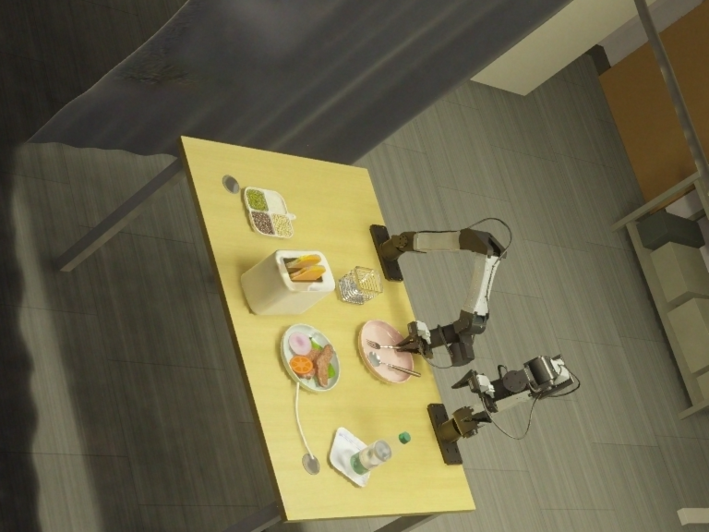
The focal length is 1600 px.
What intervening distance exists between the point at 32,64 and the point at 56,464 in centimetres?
149.3

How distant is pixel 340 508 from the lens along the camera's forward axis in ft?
14.341

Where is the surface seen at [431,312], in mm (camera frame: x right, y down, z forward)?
(306, 185, 6340)

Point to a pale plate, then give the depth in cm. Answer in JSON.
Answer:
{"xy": [313, 333], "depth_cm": 462.1}

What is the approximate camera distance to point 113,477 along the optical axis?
483.4cm

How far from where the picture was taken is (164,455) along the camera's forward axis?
5019mm

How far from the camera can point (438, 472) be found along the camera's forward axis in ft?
15.537

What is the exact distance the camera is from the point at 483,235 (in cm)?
477.6

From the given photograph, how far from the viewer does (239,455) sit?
17.196 ft

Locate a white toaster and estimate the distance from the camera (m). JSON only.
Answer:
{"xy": [259, 284], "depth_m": 4.463}

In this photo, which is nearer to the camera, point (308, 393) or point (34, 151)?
point (308, 393)

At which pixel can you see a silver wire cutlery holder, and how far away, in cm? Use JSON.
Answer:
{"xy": [347, 296], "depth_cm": 481.8}

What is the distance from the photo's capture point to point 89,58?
566.9 centimetres

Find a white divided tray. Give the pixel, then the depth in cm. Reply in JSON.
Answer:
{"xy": [270, 205], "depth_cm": 476.7}

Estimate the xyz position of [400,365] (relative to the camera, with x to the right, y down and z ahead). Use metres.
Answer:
(0.139, 0.301, 4.844)

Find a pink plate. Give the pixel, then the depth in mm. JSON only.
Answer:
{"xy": [390, 374], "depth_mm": 4790}

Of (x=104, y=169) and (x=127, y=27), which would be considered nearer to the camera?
(x=104, y=169)

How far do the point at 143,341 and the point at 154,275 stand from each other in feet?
0.913

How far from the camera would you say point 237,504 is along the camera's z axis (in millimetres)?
5131

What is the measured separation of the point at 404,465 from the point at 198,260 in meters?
1.289

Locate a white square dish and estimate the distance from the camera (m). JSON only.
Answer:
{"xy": [342, 450], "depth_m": 4.484}

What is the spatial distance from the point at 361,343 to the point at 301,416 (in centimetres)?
38.3
